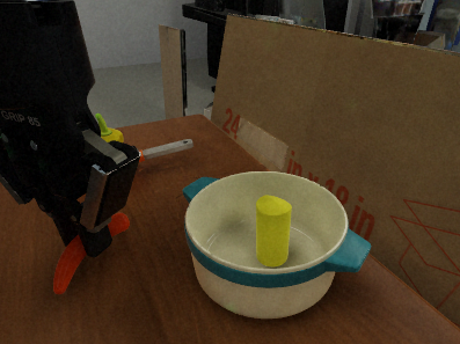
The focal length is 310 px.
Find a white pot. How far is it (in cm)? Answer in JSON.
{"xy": [316, 229], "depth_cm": 28.1}
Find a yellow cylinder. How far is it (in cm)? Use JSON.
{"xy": [269, 232], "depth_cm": 23.5}
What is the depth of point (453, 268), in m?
0.252
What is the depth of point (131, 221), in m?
0.310
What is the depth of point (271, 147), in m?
0.430
